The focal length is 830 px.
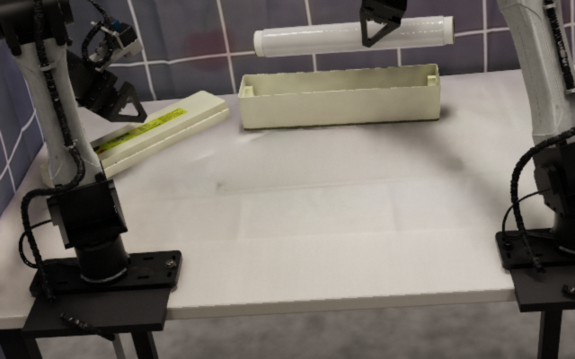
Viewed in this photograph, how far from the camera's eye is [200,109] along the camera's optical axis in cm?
145.6

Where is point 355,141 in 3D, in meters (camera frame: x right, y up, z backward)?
(0.112, 0.063, -1.374)

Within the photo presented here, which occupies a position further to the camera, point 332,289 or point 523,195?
point 523,195

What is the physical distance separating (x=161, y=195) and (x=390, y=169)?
0.358 metres

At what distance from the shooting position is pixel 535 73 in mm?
1005

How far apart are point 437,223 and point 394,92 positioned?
0.986 ft

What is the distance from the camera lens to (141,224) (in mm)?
1235

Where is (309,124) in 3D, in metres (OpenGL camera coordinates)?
(0.037, 0.094, -1.420)

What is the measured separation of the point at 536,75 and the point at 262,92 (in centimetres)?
59.3

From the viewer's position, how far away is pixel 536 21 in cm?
98.6

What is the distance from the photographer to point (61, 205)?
1.044 m

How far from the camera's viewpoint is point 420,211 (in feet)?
3.905

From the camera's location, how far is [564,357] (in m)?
1.920

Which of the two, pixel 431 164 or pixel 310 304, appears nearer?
pixel 310 304

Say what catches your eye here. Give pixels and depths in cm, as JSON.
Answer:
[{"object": "long white tube", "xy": [288, 38], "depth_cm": 139.1}, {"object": "long cream lid", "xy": [195, 107], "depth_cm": 146.7}, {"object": "long cream open box", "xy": [308, 96], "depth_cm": 139.3}]

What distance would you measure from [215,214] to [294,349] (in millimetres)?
882

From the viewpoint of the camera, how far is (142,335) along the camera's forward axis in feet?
5.990

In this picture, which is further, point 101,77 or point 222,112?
point 222,112
